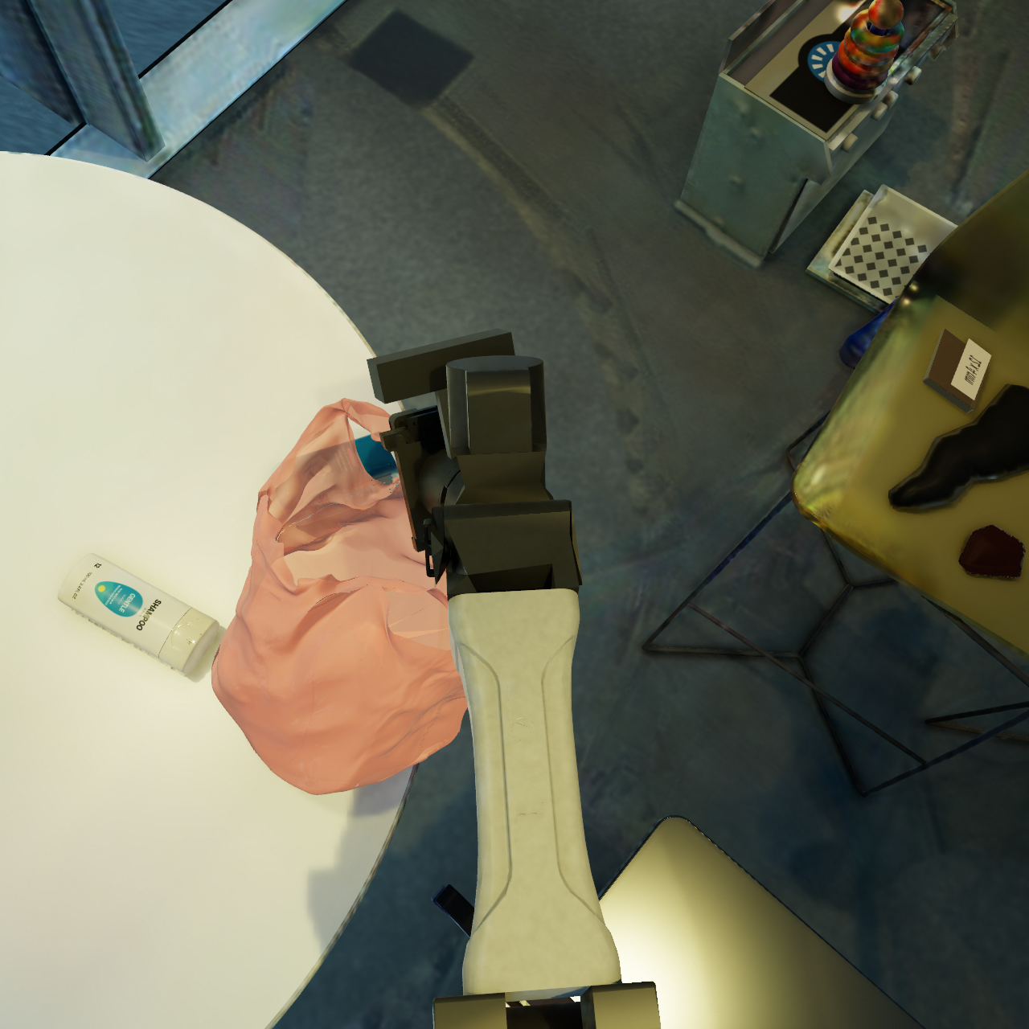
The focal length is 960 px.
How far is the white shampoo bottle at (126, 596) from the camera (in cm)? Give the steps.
Real size ≈ 4.5 cm
Opposite edges: (108, 629), (138, 577)
Apparent size = √((138 - 108)² + (629 - 577)²) = 60 px
Distance = focal length · real size / apparent size = 960 · 4.5 / 60 = 72.0 cm
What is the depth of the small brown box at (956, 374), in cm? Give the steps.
Real size ≈ 9.0 cm
Opposite edges: (947, 399), (969, 339)
Apparent size = √((969 - 947)² + (399 - 339)²) = 64 px
Distance = focal length · real size / apparent size = 960 · 9.0 / 64 = 135.0 cm
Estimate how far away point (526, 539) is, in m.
0.497
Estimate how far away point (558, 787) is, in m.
0.431
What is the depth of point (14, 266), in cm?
88.0
